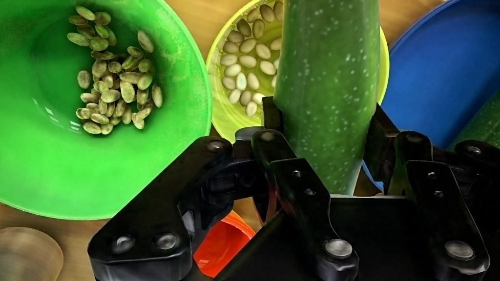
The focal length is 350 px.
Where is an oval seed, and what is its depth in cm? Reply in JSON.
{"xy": [85, 77], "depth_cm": 24.6}
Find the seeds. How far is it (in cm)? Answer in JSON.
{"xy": [144, 83], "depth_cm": 23.9}
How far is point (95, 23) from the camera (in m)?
0.234
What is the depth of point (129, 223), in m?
0.086
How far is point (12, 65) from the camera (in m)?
0.231
